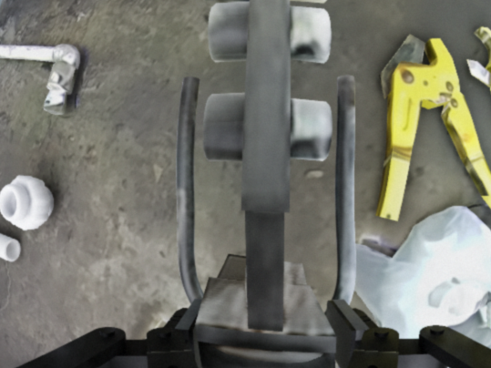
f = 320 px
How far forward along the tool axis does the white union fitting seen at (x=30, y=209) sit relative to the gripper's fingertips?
Roughly 16.6 cm.
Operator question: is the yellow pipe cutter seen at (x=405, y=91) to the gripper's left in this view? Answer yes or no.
No
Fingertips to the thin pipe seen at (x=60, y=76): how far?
Roughly 35.9 cm.
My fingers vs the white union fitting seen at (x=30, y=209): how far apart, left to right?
I'd say 27.5 cm left.
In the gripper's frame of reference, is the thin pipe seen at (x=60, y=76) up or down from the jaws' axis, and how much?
Move 18.7 cm up.
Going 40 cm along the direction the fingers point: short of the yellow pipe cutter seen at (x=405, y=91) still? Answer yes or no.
No
